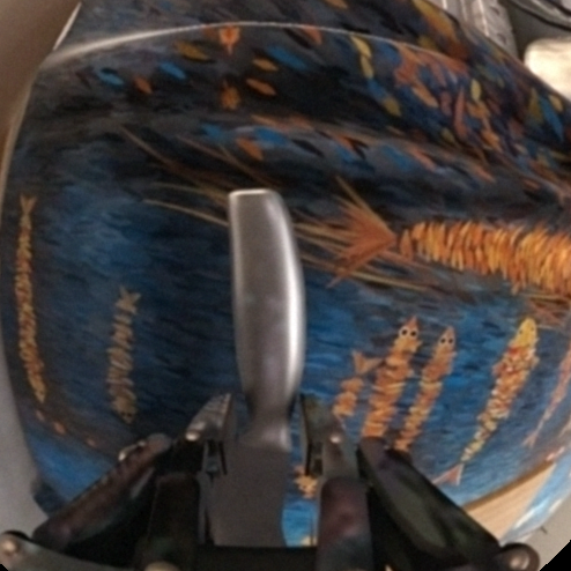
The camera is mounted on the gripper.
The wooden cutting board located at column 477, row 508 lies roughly 37.2 centimetres from the fingertips.
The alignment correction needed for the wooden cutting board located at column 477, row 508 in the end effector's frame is 27.0 centimetres to the right and 25.4 centimetres down.
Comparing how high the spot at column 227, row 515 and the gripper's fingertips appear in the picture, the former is lower.
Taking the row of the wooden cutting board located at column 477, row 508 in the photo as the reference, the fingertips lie above it.
